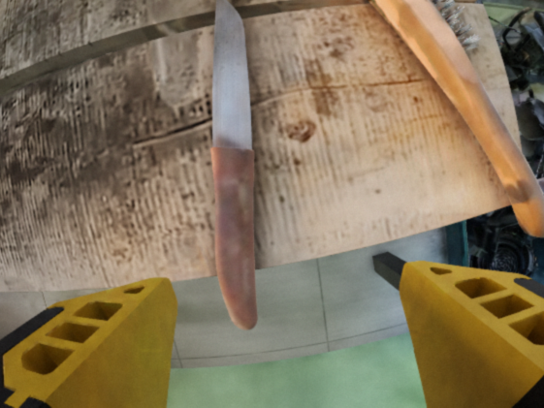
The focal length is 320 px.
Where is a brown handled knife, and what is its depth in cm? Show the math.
Position in the image: (240, 246)
Edges: (212, 163), (253, 162)
Apparent size = sqrt((253 - 212)**2 + (163 - 162)**2) = 41 px
Real size ~ 2.0 cm
Distance = focal length * real size / apparent size = 320 * 2.0 / 41 = 15.6 cm
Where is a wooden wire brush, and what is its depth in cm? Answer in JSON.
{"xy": [443, 64], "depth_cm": 14.4}
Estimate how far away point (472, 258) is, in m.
0.738
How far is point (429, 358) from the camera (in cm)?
7.2
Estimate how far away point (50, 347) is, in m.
0.048
